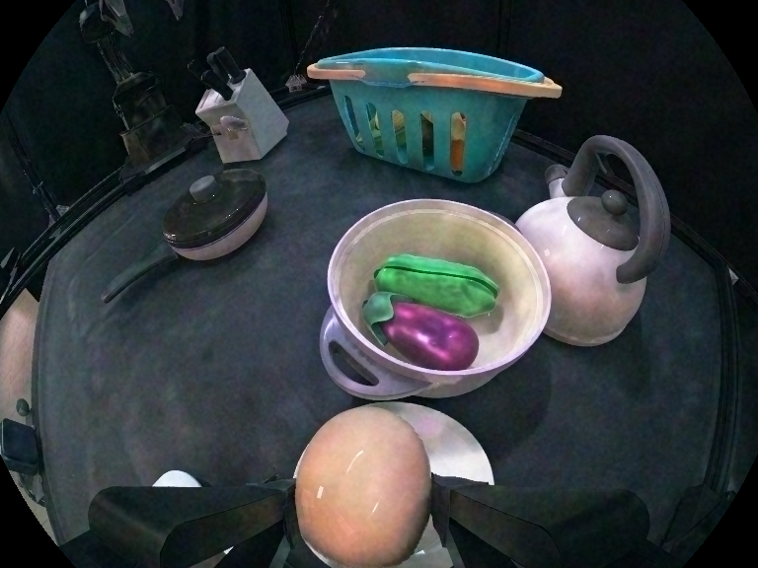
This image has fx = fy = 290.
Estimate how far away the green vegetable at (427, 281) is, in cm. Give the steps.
True size ≈ 7.5 cm
Edge pixels: (377, 269), (495, 299)
Size in the image = √((495 − 377)² + (299 − 269)²) = 122 px
Depth = focal length × true size / size in the image = 290 × 7.5 / 122 = 17.8 cm
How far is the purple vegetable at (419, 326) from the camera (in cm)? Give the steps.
True size ≈ 3.2 cm
Edge pixels: (406, 359), (429, 306)
Size in the image = √((429 − 406)² + (359 − 306)²) = 58 px
Depth = focal length × true size / size in the image = 290 × 3.2 / 58 = 16.0 cm
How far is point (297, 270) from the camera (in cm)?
22.3
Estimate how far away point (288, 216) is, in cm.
27.0
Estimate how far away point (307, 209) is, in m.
0.275
